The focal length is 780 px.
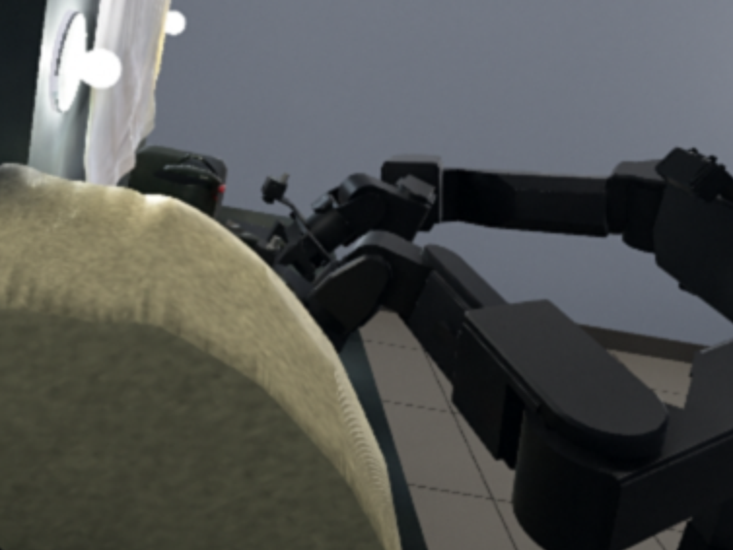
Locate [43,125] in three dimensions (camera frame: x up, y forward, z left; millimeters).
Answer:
(138, 684, 305)

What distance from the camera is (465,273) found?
0.803 metres

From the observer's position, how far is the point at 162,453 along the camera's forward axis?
0.537 metres

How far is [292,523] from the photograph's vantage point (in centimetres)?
57.2

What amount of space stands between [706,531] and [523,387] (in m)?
0.683

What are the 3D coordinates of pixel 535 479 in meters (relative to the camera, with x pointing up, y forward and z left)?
(-0.136, 0.614, -0.108)

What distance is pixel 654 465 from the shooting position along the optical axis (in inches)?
23.21

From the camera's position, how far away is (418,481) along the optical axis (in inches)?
87.46

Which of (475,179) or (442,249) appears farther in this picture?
(475,179)

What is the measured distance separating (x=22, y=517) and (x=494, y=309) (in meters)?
0.400

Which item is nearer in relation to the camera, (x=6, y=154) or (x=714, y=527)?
(x=6, y=154)

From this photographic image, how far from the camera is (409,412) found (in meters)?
2.534

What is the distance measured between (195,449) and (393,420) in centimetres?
195.7

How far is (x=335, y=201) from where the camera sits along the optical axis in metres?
1.067

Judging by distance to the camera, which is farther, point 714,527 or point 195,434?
point 714,527

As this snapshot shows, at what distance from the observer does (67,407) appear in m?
0.515

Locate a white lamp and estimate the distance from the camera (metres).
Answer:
(61, 88), 0.683 metres

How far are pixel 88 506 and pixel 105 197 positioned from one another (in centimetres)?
22.2

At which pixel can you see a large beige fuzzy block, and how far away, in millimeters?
[137,463], 537 millimeters
